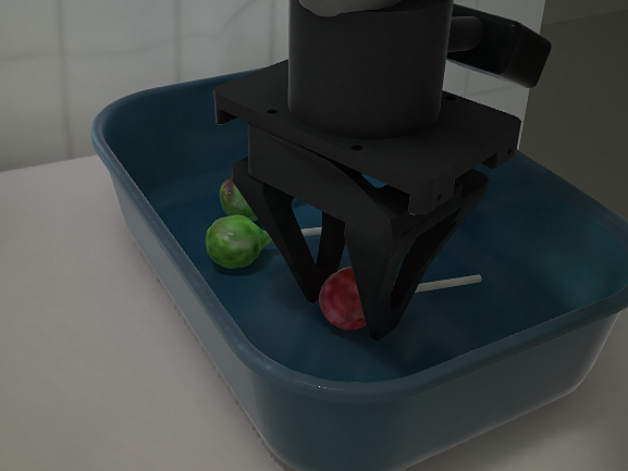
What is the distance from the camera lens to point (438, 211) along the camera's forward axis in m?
0.29

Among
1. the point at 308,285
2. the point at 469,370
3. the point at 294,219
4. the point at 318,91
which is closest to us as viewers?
the point at 469,370

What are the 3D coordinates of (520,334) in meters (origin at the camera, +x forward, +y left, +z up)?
(0.266, -0.068, -0.033)

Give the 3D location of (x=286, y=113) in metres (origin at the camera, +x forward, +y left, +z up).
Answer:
(0.296, 0.010, 0.044)

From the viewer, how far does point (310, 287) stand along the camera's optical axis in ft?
1.18

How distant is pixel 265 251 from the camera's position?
1.332 ft

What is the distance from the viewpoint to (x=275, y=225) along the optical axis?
327 mm

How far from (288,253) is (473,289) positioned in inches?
3.87

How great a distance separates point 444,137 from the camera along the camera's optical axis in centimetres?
28.4

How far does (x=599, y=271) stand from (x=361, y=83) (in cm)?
13.9

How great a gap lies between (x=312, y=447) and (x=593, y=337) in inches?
4.39

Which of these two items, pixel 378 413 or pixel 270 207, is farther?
pixel 270 207

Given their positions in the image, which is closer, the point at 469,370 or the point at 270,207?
the point at 469,370

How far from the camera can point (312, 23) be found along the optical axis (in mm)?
266

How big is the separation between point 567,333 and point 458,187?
0.213ft

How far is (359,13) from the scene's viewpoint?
0.26 m

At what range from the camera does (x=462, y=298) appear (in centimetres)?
37.8
